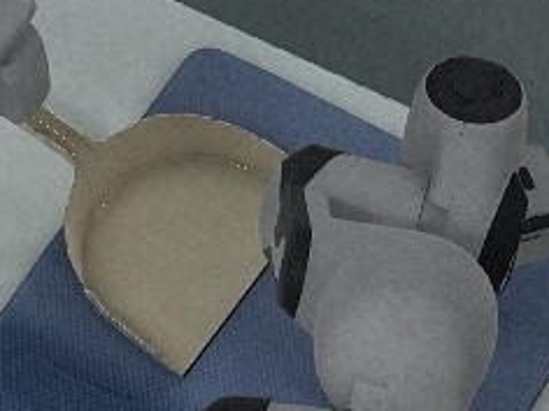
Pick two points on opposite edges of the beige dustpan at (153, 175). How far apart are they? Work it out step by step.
Physical span ≈ 17.8 cm
Edge pixels: (77, 278), (198, 116)
Span in the image = √((198 - 77)² + (278 - 116)²) = 202 px
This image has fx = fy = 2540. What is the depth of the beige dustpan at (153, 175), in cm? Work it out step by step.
Depth = focal length × physical span / span in the image = 2540 × 17.8 / 202 = 223.8 cm
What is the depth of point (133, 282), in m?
2.18
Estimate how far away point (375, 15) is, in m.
3.24
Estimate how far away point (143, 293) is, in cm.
217.0
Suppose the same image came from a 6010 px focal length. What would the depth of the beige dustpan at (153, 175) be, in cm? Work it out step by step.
Depth = focal length × physical span / span in the image = 6010 × 17.8 / 202 = 529.6 cm
